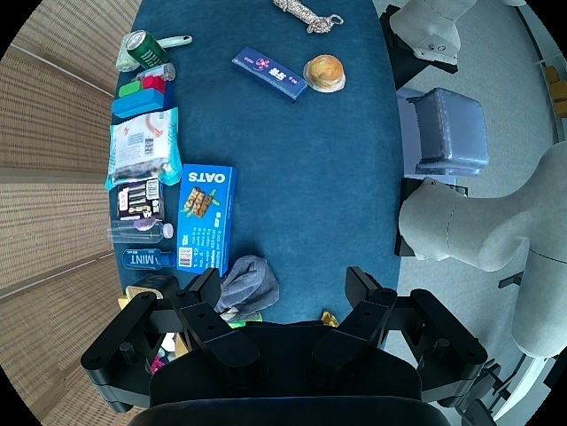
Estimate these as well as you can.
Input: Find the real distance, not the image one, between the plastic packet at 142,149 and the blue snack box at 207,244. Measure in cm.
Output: The distance of the plastic packet at 142,149 from the blue snack box at 207,244 is about 23.2 cm.
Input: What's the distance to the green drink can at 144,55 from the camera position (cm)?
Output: The scene depth at the green drink can at 144,55 is 31.9 cm.
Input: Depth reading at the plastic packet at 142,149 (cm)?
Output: The depth of the plastic packet at 142,149 is 36.3 cm.
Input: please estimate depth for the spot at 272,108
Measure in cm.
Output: The depth of the spot at 272,108 is 41.7 cm.
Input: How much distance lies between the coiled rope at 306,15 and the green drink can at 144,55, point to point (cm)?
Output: The 3D distance between the coiled rope at 306,15 and the green drink can at 144,55 comes to 36.9 cm.
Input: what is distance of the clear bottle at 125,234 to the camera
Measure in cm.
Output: From where the picture was taken, the clear bottle at 125,234 is about 38.4 cm away.
